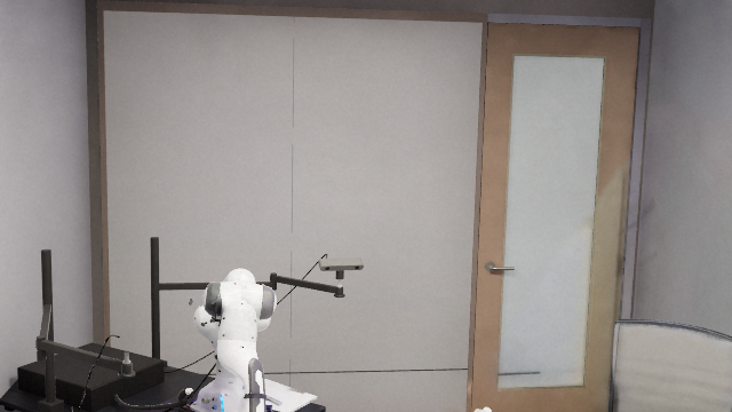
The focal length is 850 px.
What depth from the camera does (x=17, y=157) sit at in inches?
128.74

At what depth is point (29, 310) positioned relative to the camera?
3433 millimetres

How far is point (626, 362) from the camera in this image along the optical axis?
3.50m

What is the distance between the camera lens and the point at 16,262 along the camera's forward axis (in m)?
3.27

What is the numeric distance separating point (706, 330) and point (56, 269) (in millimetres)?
2788

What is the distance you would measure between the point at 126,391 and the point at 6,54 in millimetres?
1314

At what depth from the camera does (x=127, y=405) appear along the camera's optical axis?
9.815 ft

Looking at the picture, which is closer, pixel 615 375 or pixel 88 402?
pixel 88 402

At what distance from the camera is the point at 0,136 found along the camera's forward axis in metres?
3.08

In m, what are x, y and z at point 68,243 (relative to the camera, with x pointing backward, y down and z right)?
(-4.018, 0.175, -1.405)

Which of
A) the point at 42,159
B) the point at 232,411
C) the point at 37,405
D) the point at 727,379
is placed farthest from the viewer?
the point at 42,159

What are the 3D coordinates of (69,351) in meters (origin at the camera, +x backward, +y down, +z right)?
(-2.386, 0.409, -0.832)

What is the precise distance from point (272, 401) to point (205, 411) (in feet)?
0.90

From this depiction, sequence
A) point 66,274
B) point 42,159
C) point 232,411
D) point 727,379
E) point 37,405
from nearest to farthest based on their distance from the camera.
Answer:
point 232,411 → point 37,405 → point 727,379 → point 42,159 → point 66,274

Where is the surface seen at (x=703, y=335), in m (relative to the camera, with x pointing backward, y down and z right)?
(-3.410, 0.520, 1.353)

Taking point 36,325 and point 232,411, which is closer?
point 232,411

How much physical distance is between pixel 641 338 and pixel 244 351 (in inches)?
72.54

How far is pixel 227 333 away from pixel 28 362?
4.668 ft

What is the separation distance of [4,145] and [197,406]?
118.8 cm

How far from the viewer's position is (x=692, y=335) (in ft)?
11.26

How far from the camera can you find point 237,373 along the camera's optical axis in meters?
2.39

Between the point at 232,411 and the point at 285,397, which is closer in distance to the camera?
the point at 232,411

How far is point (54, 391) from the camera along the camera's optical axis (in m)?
2.99
